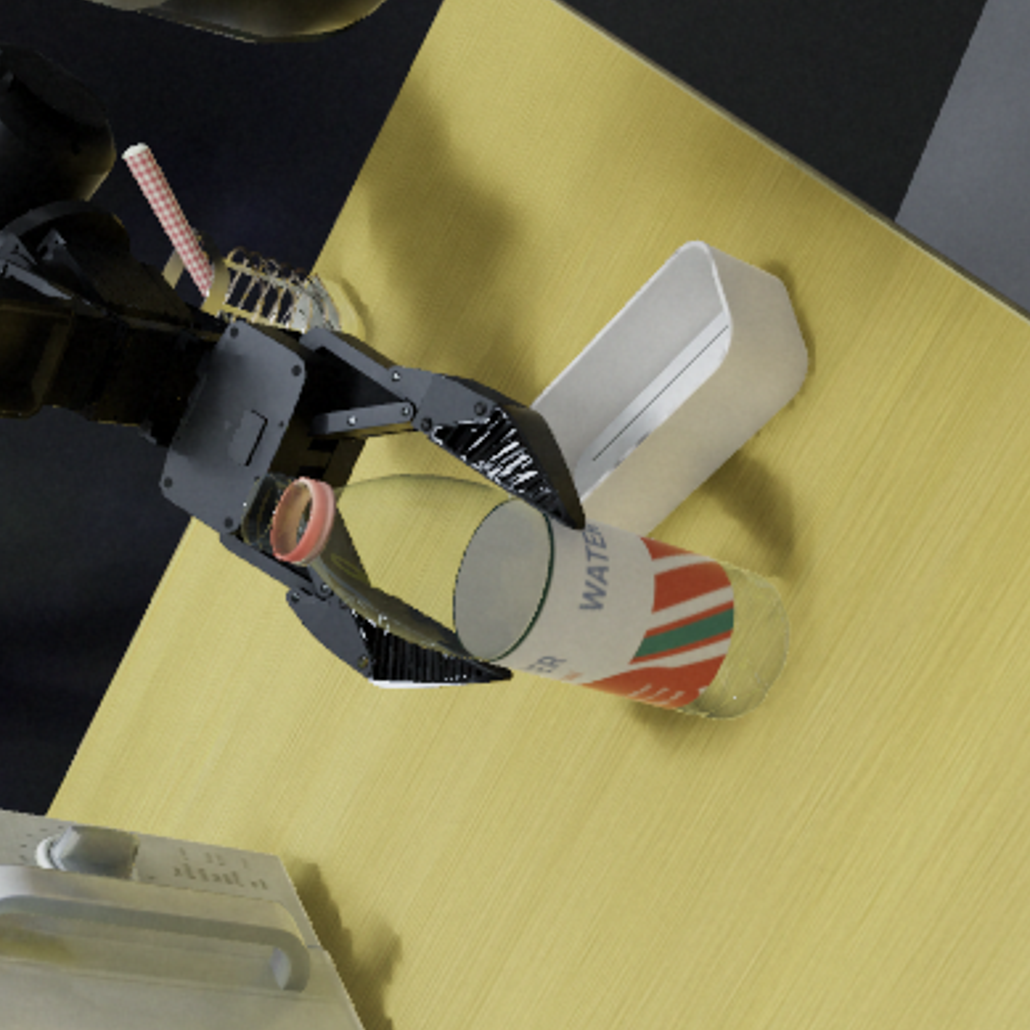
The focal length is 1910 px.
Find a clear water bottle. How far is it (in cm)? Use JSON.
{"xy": [607, 636], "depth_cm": 72.2}
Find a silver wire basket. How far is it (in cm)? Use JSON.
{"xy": [321, 295], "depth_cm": 117.7}
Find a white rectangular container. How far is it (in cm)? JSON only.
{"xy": [610, 417], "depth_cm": 90.7}
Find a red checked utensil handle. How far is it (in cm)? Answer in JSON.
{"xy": [149, 186], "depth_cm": 109.1}
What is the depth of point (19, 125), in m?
0.810
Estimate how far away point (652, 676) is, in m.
0.743
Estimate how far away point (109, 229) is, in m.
0.833
